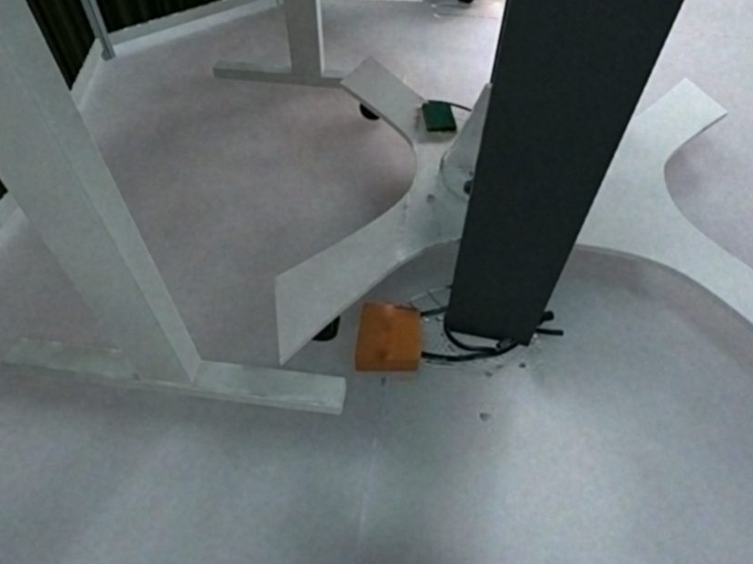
Input: Not the length, the width: how wide is the orange block at pixel x=389, y=327?
Output: 10 centimetres
Input: From the camera, how far is the orange block at pixel x=389, y=327?
Output: 78 centimetres
